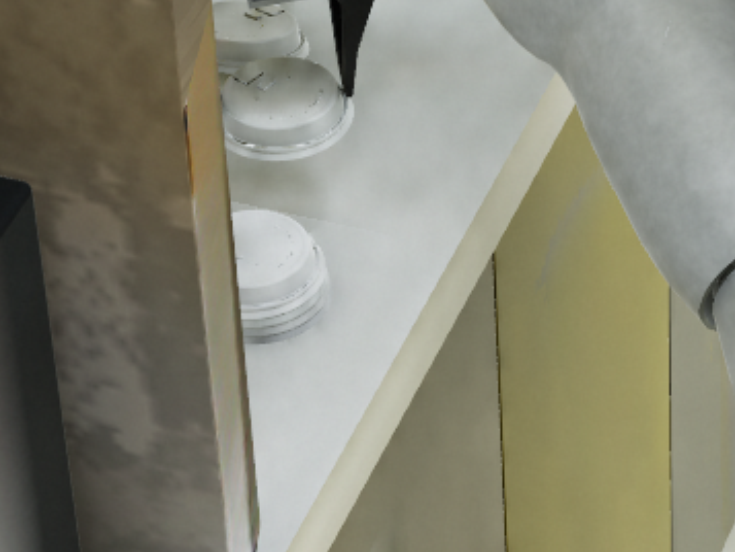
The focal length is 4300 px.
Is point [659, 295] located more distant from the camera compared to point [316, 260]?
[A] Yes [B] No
A

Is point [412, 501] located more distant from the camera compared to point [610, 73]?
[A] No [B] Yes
B

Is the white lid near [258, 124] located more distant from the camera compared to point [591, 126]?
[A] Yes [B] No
A

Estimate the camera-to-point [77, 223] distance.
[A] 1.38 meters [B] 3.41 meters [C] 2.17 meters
C

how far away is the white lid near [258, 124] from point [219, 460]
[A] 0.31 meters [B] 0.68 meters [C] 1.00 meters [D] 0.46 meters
A

